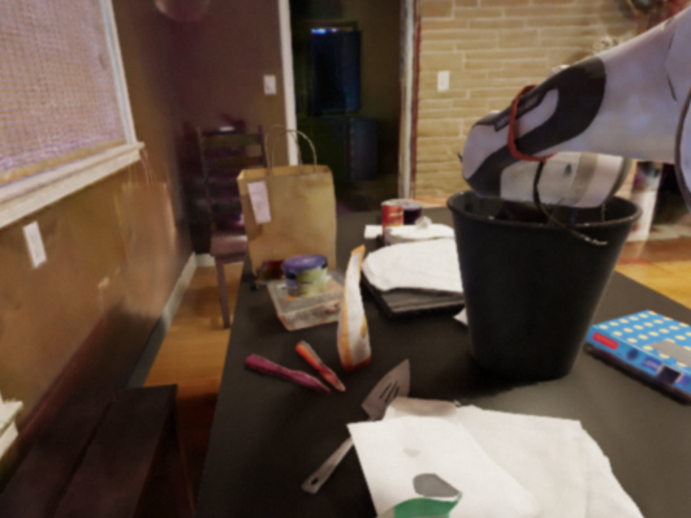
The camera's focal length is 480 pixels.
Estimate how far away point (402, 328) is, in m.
0.951
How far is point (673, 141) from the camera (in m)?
0.326
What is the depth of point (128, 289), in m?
2.083
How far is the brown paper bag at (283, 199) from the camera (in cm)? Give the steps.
True span ≈ 21.9 cm
Edges: (242, 204), (334, 193)
Span in the image = √((334 - 242)² + (204 - 193)²) = 93 px
Distance = focal length × true span / span in the image = 480 × 21.9 / 93 = 113.0 cm
